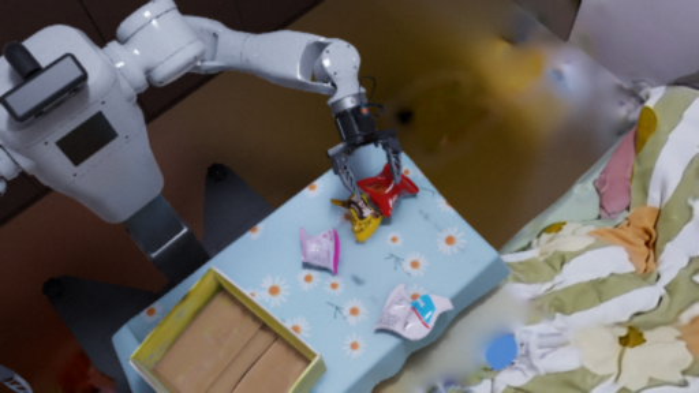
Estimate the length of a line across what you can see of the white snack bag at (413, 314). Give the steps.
Real size ≈ 9.2 cm
Endpoints: (406, 338), (420, 296)
Size in pixels = √((420 - 406)² + (338 - 296)²) = 44 px
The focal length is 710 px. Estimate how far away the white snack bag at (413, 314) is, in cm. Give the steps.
Distance from the camera = focal length · real size / size in pixels = 710 · 9.2 / 44 = 148.5 cm
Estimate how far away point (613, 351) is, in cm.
164.9
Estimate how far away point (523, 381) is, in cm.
161.4
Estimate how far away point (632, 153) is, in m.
1.81
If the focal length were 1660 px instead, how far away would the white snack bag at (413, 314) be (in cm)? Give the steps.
Distance from the camera = focal length · real size / size in pixels = 1660 · 9.2 / 44 = 347.1 cm
